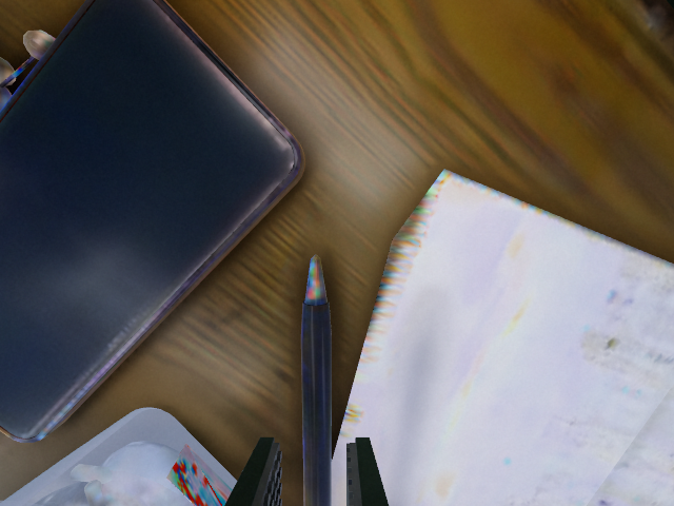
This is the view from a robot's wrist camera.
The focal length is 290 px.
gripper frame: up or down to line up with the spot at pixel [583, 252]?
up
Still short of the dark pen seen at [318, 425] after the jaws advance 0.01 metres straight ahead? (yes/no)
yes
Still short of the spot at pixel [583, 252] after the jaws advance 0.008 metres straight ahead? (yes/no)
yes
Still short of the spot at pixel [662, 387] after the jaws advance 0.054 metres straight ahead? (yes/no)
no
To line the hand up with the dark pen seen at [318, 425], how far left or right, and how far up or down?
right by 0.000 metres, up by 0.005 metres
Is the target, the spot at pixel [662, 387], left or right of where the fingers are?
right
